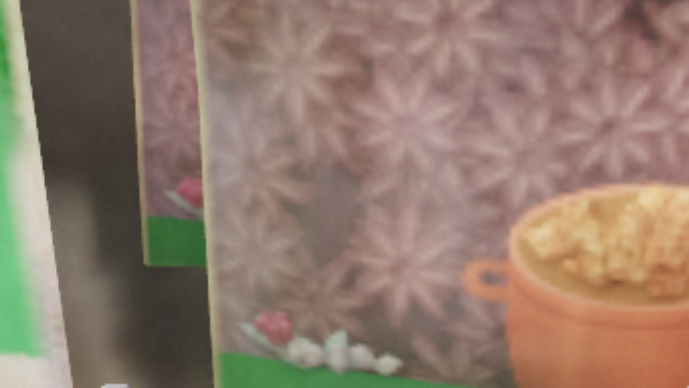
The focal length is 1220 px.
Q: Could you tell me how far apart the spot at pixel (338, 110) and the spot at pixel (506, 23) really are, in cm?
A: Roughly 3.4 centimetres in a straight line.
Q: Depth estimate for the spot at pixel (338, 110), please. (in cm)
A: Approximately 21.9 centimetres.
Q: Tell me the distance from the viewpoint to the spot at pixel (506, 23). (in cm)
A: Its depth is about 20.7 centimetres.
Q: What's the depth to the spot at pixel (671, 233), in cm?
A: Maybe 21.4 centimetres.
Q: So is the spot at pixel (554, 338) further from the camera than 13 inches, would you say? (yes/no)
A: No
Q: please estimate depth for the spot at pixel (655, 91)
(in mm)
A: Looks like 207 millimetres.
